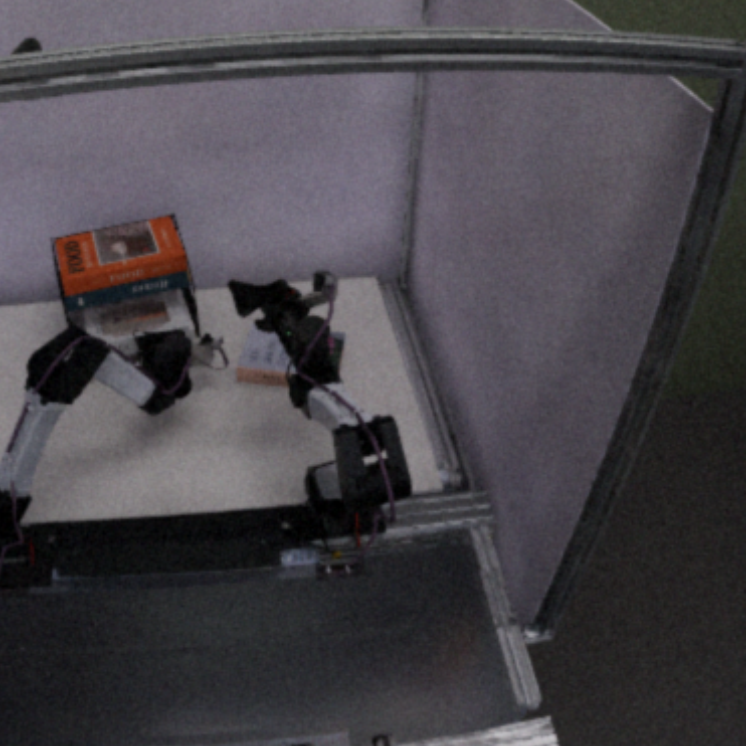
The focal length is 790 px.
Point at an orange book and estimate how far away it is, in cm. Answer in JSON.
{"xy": [85, 272], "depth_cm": 163.2}
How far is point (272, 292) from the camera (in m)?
1.344
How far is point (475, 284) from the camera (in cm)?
147.9
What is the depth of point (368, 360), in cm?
178.6
